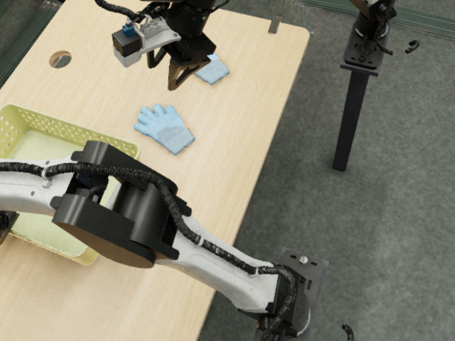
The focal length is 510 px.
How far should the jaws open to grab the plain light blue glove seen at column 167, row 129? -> 0.078 m.
